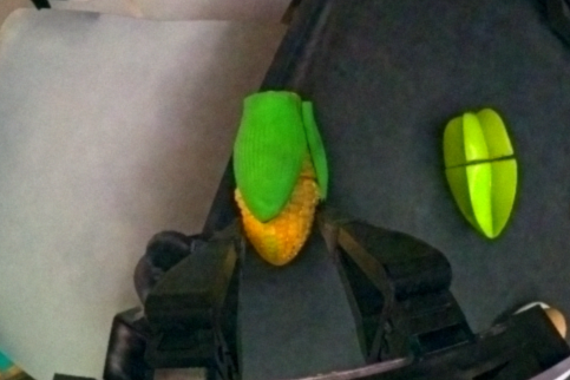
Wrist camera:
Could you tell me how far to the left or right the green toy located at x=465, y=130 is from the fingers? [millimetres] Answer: right 105
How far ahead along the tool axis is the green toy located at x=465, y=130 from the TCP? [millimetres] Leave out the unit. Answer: 10
